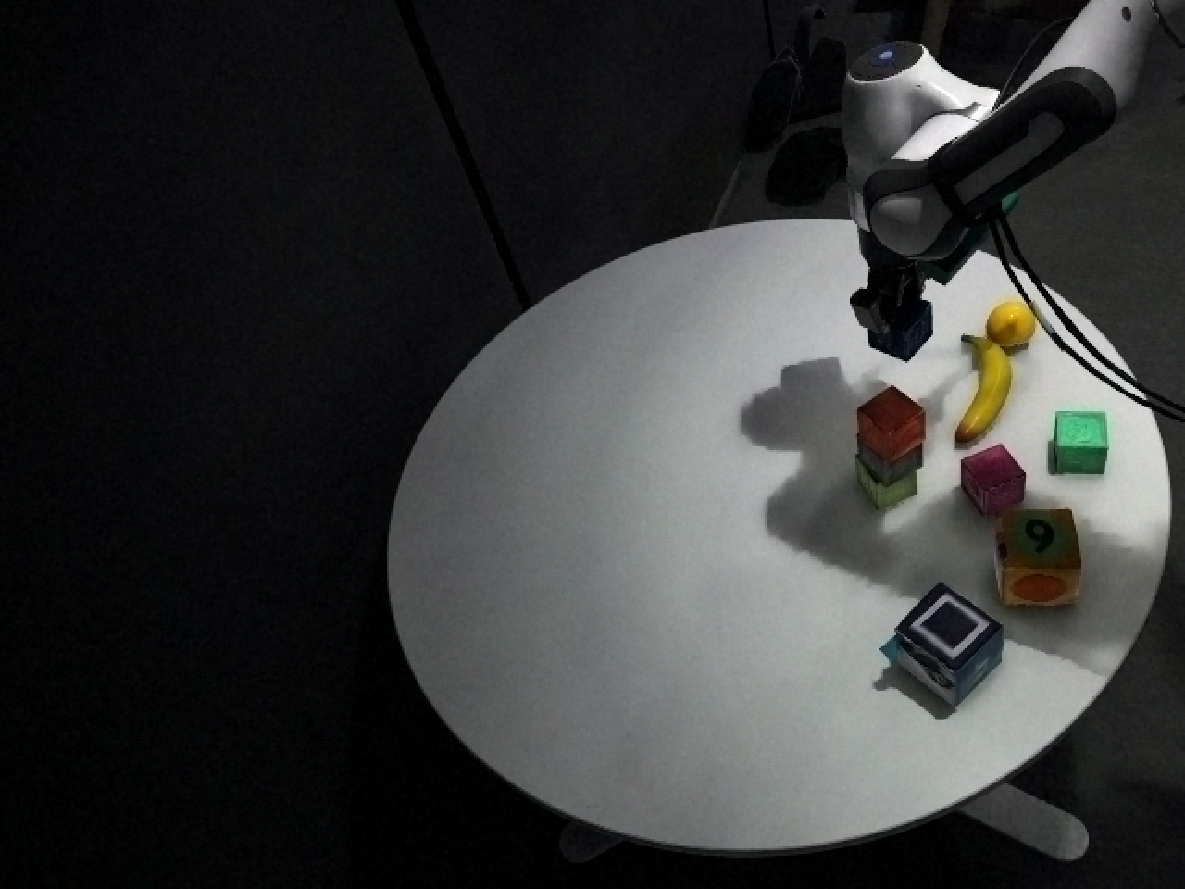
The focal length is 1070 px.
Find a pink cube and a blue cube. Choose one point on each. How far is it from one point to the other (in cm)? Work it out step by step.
Pink cube: at (998, 475), depth ≈ 124.0 cm
Blue cube: at (913, 339), depth ≈ 124.1 cm
Gap in the image plane ≈ 18.5 cm
Depth gap = 124.1 - 124.0 = 0.1 cm
Distance = √(gap in the image plane² + depth gap²) = √(18.5² + 0.1²) = 18.5 cm
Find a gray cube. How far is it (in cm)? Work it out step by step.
Pixel: (908, 458)
Edges: (859, 459), (921, 468)
Apparent size = √((921 - 859)² + (468 - 459)²) = 63 px
True size ≈ 7.3 cm
Depth = focal length · true size / apparent size = 1070 · 7.3 / 63 = 124.0 cm
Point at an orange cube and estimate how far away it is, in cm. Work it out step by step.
Pixel: (891, 408)
Edges: (864, 442), (918, 405)
Apparent size = √((918 - 864)² + (442 - 405)²) = 65 px
True size ≈ 7.7 cm
Depth = focal length · true size / apparent size = 1070 · 7.7 / 65 = 126.8 cm
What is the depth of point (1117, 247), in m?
2.463
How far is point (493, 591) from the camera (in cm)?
137.8
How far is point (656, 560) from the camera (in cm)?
134.6
